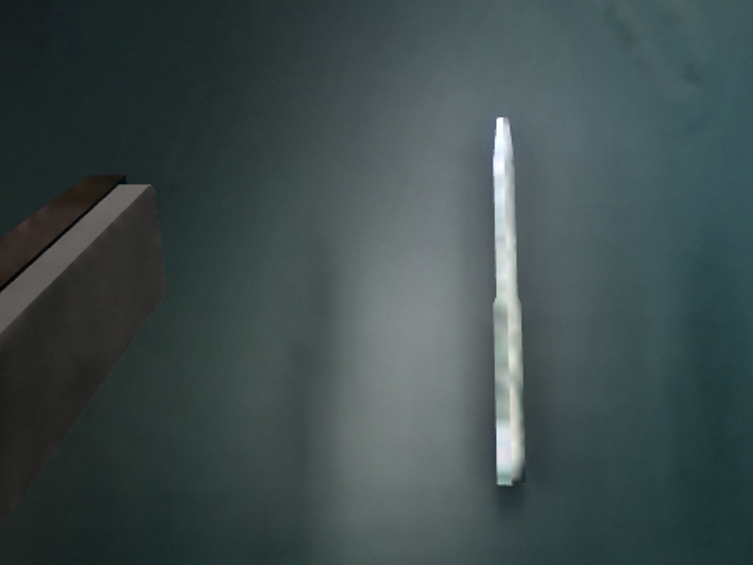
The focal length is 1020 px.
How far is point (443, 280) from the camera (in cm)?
19.1
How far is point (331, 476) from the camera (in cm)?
18.6
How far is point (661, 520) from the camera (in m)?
0.186
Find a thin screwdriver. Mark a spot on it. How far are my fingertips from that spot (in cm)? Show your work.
Where the fingertips would meet: pixel (473, 236), depth ≈ 9.9 cm
Thin screwdriver: pixel (514, 373), depth ≈ 18.4 cm
Ahead = object depth - fingertip depth = 18.4 - 9.9 = 8.5 cm
Right of the fingertips ≈ 0.5 cm
Down from the fingertips ≈ 2.5 cm
Total distance = sqrt(ahead^2 + right^2 + down^2) = sqrt(8.5^2 + 0.5^2 + 2.5^2) = 8.9 cm
